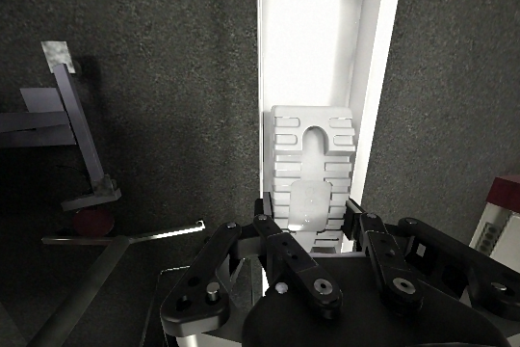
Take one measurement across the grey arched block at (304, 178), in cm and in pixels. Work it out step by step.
Physical size ≈ 5.8 cm
Edges: (268, 177), (350, 180)
Size in the image = sqrt((350 - 268)^2 + (180 - 177)^2) = 82 px
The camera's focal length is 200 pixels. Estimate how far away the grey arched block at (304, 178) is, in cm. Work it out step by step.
Distance from the camera = focal length * physical size / size in the image = 200 * 5.8 / 82 = 14.1 cm
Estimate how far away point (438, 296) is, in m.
0.071
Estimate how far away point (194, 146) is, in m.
0.840
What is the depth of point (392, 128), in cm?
96.7
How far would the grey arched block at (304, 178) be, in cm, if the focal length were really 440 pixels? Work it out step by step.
Distance from the camera = focal length * physical size / size in the image = 440 * 5.8 / 82 = 31.1 cm
